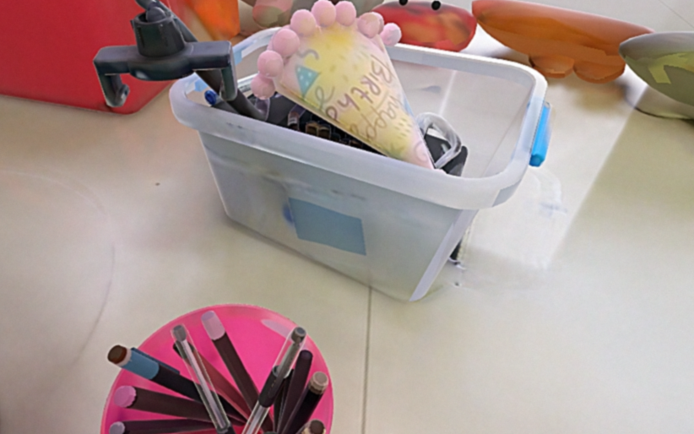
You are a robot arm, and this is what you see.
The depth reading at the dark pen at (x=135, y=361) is 21.0 cm.
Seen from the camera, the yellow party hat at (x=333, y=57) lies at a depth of 35.9 cm.
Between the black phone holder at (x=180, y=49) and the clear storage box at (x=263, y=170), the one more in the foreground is the black phone holder.
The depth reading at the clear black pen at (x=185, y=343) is 23.2 cm.
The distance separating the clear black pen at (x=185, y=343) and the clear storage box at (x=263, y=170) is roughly 18.8 cm.
